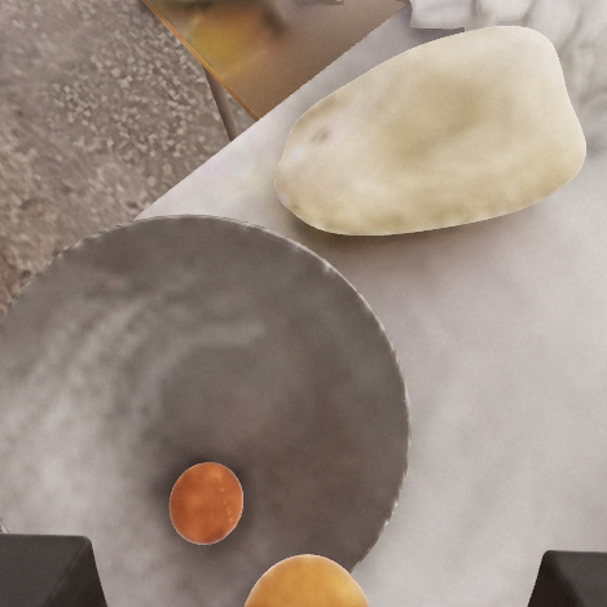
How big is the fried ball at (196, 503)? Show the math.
Physical size ≈ 3.4 cm
Endpoints: (169, 503), (242, 503)
Apparent size = 242 − 169 = 73 px
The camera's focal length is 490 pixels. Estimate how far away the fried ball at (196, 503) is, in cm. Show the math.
Depth = focal length × physical size / apparent size = 490 × 3.4 / 73 = 22.8 cm
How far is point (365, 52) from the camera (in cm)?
32.6
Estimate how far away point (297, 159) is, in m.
0.251
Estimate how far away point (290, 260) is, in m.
0.224
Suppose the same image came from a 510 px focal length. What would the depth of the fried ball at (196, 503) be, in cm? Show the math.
Depth = focal length × physical size / apparent size = 510 × 3.4 / 73 = 23.8 cm
